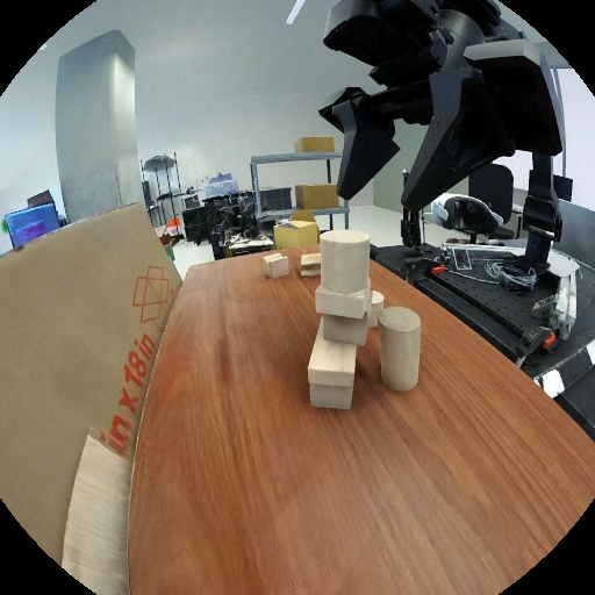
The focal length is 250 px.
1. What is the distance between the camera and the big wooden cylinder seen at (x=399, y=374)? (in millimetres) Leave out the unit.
165
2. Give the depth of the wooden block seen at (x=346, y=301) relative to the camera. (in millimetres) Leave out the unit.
139
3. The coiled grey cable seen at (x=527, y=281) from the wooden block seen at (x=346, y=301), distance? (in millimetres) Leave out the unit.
435
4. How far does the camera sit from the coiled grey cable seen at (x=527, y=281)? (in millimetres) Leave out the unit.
317
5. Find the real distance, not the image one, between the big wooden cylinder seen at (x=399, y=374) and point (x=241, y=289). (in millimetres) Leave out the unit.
256
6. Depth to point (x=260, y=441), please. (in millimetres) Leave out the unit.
146
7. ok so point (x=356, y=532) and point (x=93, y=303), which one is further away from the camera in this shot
point (x=93, y=303)
